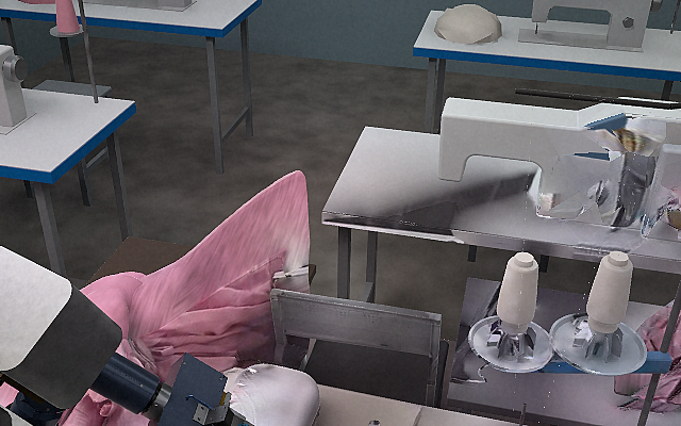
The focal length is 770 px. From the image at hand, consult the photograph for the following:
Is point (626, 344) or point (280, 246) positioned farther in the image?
point (280, 246)

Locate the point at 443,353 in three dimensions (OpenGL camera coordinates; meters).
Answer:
(0.273, -0.372, -2.055)

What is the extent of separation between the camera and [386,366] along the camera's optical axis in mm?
2006

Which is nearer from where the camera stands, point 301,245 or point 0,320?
point 0,320

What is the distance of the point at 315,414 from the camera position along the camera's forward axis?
1.389m

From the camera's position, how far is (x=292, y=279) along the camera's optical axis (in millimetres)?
1677

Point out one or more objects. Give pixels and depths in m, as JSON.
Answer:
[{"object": "thread stand trays", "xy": [497, 343], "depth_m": 1.197}, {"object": "thread cone", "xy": [608, 276], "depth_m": 1.105}]

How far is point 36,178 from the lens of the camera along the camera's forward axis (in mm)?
2273

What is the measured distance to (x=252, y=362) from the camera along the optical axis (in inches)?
64.20

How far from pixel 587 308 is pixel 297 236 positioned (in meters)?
0.735

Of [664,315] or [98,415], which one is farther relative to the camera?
[664,315]

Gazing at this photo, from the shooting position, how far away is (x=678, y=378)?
1632mm

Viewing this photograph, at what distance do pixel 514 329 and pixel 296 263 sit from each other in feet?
2.110

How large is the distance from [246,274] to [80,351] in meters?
1.094

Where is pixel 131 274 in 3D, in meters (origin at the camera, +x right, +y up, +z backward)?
(-0.420, -0.123, -1.554)

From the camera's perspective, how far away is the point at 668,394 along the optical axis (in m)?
1.623

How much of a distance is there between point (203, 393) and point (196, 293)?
1.490 feet

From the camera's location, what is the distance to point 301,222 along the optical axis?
68.56 inches
